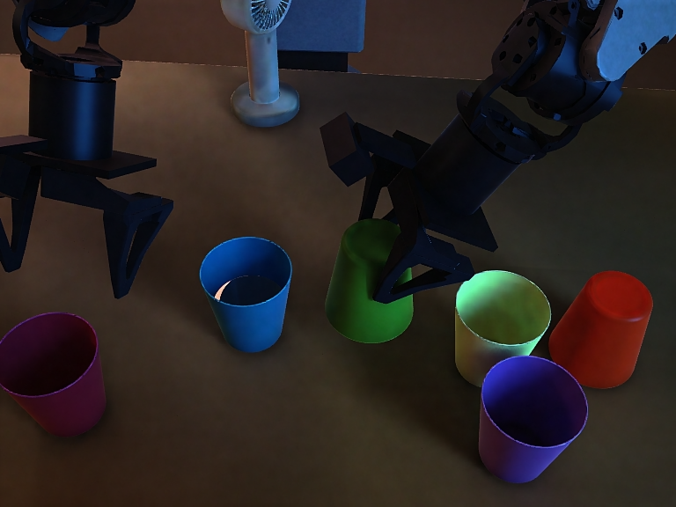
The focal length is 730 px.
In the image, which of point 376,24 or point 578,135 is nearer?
point 578,135

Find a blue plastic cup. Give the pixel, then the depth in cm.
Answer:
(252, 277), 66.8 cm

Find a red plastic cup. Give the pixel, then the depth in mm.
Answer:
(617,310), 594 mm

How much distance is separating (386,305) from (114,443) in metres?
0.252

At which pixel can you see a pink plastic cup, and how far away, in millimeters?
[44, 375], 615 millimeters

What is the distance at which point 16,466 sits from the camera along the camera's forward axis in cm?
58.5

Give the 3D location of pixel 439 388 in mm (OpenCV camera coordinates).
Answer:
(90, 119, 641)

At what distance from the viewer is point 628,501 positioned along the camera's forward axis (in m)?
0.575

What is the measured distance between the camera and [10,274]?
2.359ft

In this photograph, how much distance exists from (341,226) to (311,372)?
0.184m

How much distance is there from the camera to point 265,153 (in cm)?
84.9

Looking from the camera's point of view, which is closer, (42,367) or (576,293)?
(42,367)

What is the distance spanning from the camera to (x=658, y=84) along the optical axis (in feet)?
7.327

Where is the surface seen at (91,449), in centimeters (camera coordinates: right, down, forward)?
(-20.3, 16.1, 59.6)

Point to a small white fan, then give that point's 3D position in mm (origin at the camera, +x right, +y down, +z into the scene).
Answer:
(253,17), at (-93, -262, 804)

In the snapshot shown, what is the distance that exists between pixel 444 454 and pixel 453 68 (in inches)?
72.96

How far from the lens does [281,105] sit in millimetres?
883

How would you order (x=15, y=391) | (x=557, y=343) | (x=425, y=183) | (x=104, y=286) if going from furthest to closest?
(x=104, y=286), (x=557, y=343), (x=15, y=391), (x=425, y=183)

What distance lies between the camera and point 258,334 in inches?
24.87

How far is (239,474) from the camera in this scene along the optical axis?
58.4 cm

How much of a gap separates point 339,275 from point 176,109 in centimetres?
42.1

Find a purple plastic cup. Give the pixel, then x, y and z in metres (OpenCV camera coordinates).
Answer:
(513, 451), at (0.128, 0.144, 0.528)
